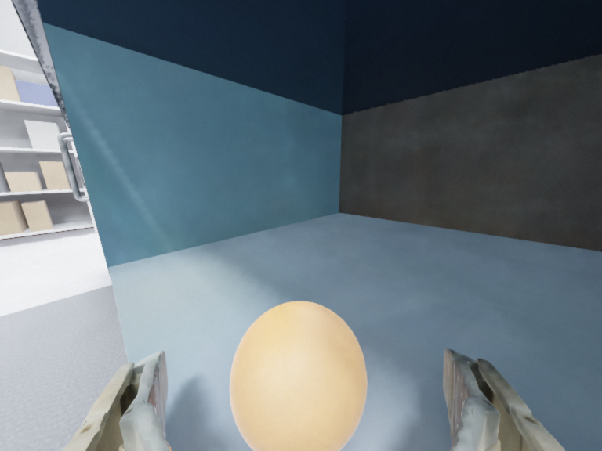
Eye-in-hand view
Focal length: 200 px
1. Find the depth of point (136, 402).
Close to 7 centimeters.
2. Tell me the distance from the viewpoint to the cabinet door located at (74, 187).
The depth is 52 centimeters.
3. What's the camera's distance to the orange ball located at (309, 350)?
8 centimeters from the camera.
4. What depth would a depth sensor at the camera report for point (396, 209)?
Estimated at 56 centimeters.
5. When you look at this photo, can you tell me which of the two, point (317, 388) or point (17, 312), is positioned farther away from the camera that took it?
Point (17, 312) is the more distant one.
